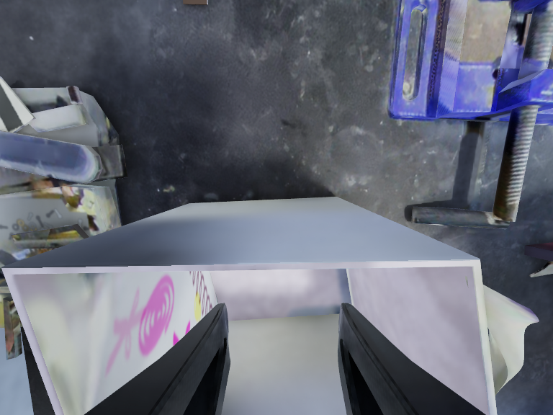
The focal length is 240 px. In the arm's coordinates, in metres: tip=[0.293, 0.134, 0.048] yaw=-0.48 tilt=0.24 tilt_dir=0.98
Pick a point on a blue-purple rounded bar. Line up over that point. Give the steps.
Blue-purple rounded bar: pixel (18, 153)
Spot straight below the gripper: (277, 237)
Error right in the picture ≈ -0.188 m
Error up in the picture ≈ 0.073 m
Picture right, in the arm's axes = (cos(yaw), sin(yaw)) = (cos(-0.48), sin(-0.48)) = (0.887, -0.462)
Picture up, in the arm's axes = (-sin(yaw), cos(yaw)) = (0.462, 0.887)
Move = error right × picture right + error up × picture up = -0.188 × (0.887, -0.462) + 0.073 × (0.462, 0.887) = (-0.133, 0.152) m
New position = tip + move = (0.293, 0.134) + (-0.133, 0.152) = (0.160, 0.286) m
Length of the move = √((-0.133)² + 0.152²) = 0.202 m
Lined up to begin with (within 0.02 m)? 0.202 ≥ 0.02, so no
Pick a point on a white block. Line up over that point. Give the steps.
White block: pixel (62, 115)
Spot straight below the gripper: (277, 237)
Error right in the picture ≈ -0.157 m
Error up in the picture ≈ 0.101 m
Picture right, in the arm's axes = (cos(yaw), sin(yaw)) = (cos(-0.48), sin(-0.48)) = (0.887, -0.462)
Picture up, in the arm's axes = (-sin(yaw), cos(yaw)) = (0.462, 0.887)
Move = error right × picture right + error up × picture up = -0.157 × (0.887, -0.462) + 0.101 × (0.462, 0.887) = (-0.093, 0.162) m
New position = tip + move = (0.293, 0.134) + (-0.093, 0.162) = (0.200, 0.296) m
Length of the move = √((-0.093)² + 0.162²) = 0.187 m
Lined up to begin with (within 0.02 m)? 0.187 ≥ 0.02, so no
